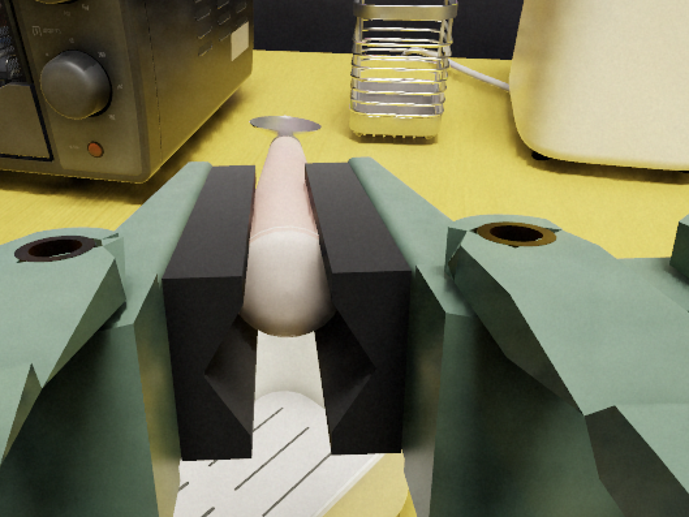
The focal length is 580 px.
In camera coordinates, the silver wire utensil holder @ (421, 97) has a depth of 21.1 inches.
From the viewpoint of this photo, point (347, 348) is 2.7 inches away.
The estimated depth of point (155, 371) from the camera is 1.9 inches.
The real-world distance between the silver wire utensil holder @ (421, 97) and point (332, 56) is approximately 8.0 inches.
